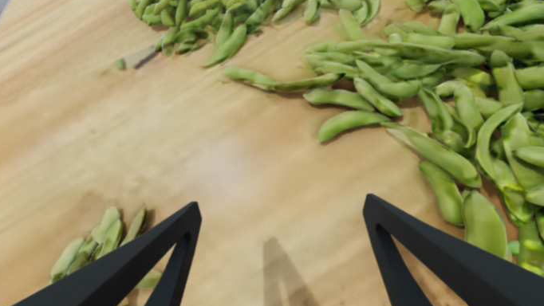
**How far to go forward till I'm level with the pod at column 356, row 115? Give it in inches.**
3.0 in

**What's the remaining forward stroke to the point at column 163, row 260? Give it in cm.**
1.6 cm

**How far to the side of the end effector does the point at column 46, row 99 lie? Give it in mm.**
left: 291 mm

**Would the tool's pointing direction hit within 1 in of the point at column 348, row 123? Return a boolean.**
false

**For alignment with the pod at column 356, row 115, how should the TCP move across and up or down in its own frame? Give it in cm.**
right: 6.2 cm; up: 2.3 cm

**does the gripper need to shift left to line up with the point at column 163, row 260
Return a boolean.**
true

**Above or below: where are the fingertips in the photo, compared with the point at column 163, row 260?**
above

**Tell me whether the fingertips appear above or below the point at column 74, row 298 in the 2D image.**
above

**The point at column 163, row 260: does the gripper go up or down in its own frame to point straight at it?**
down

